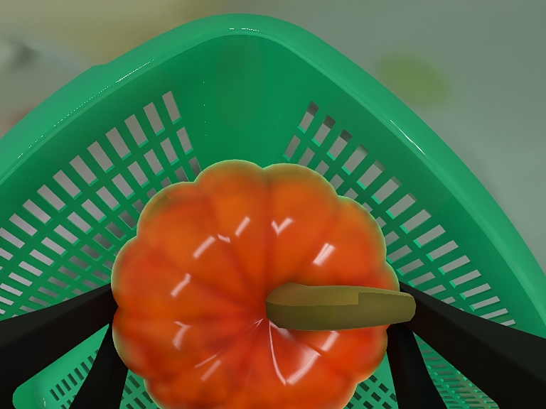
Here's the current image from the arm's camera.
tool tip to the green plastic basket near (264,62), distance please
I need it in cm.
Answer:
8.2 cm.
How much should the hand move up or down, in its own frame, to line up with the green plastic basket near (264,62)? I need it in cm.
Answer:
Up 7.3 cm.
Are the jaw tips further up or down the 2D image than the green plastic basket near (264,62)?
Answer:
Down.
